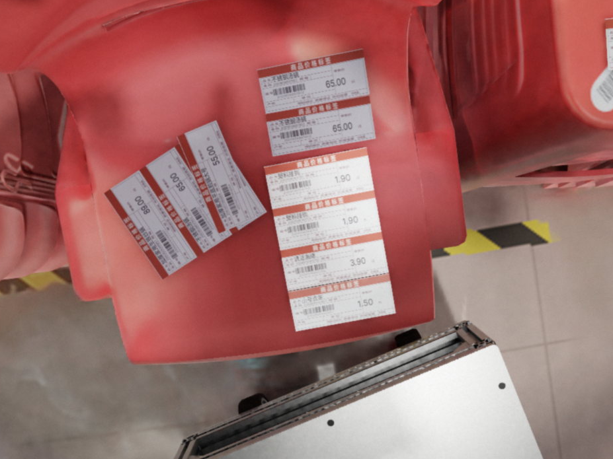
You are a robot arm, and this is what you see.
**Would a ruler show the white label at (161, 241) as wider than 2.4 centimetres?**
yes

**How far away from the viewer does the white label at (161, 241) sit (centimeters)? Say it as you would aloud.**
sixty centimetres

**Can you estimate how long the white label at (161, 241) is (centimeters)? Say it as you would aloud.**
nine centimetres

